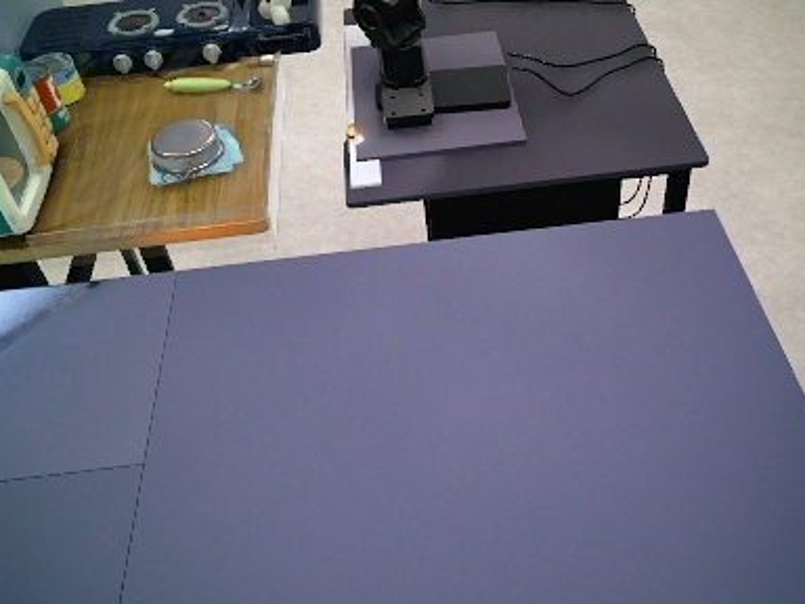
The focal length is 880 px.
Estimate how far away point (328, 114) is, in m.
2.502
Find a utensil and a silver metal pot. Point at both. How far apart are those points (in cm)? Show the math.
Utensil: pixel (183, 84), depth ≈ 133.3 cm
Silver metal pot: pixel (185, 152), depth ≈ 116.8 cm
Offset in the image plane ≈ 14.0 cm
Depth offset = 133.3 - 116.8 = 16.5 cm
Distance = sqrt(offset in the image plane^2 + depth offset^2) = sqrt(14.0^2 + 16.5^2) = 21.6 cm
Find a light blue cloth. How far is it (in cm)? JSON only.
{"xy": [229, 162], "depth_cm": 119.8}
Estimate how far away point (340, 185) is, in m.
2.268
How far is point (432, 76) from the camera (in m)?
1.302
